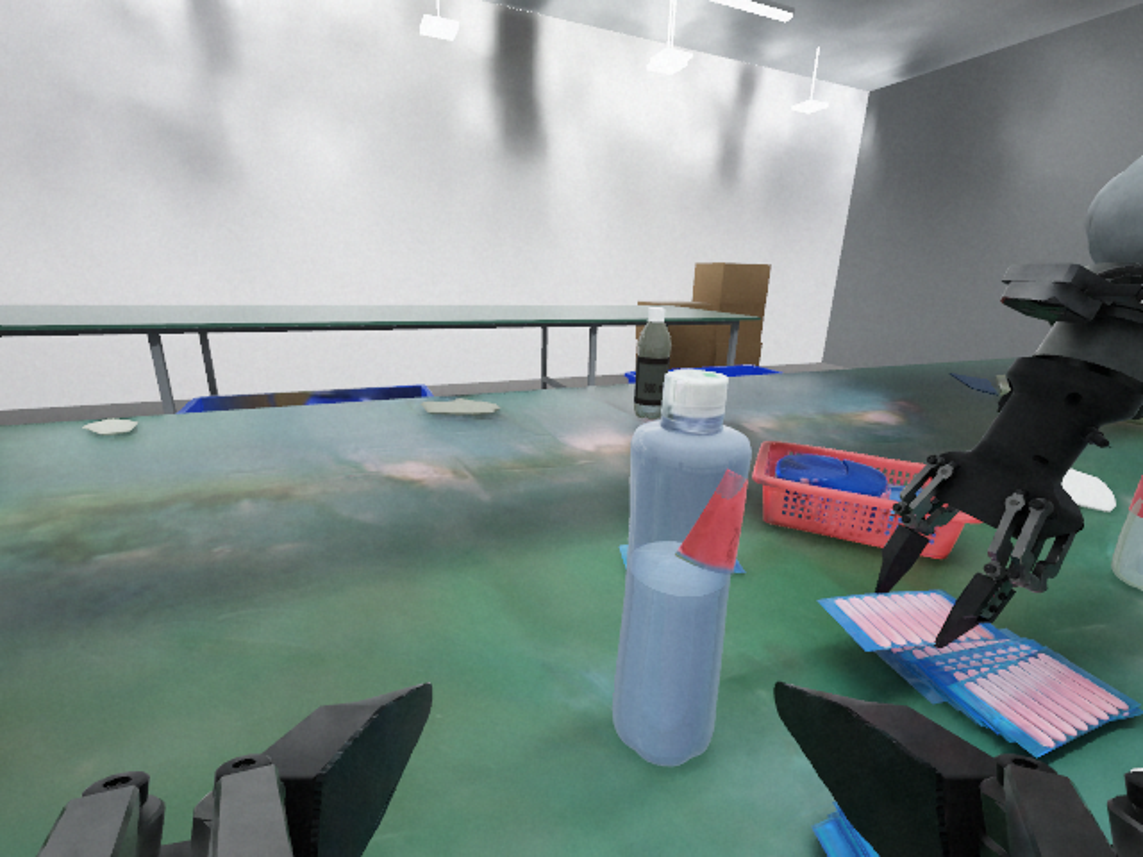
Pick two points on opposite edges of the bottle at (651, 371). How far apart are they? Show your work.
True size ~ 19.5 cm
Edges: (648, 418), (656, 318)
Size in pixels = sqrt((656 - 648)**2 + (418 - 318)**2) = 100 px
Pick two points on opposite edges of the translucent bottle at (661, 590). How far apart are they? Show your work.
True size ~ 5.6 cm
Edges: (625, 588), (728, 595)
Size in pixels = sqrt((728 - 625)**2 + (595 - 588)**2) = 103 px
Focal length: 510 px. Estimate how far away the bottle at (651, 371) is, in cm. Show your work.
Depth = focal length * true size / size in pixels = 510 * 19.5 / 100 = 99.5 cm
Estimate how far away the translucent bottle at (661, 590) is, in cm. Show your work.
Depth = focal length * true size / size in pixels = 510 * 5.6 / 103 = 27.7 cm
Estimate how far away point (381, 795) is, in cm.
9.5
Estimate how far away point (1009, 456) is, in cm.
33.7
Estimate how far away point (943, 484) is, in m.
0.377
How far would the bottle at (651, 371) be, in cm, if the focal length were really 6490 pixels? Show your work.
Depth = focal length * true size / size in pixels = 6490 * 19.5 / 100 = 1265.5 cm
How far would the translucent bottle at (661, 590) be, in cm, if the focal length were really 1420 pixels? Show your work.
Depth = focal length * true size / size in pixels = 1420 * 5.6 / 103 = 77.2 cm
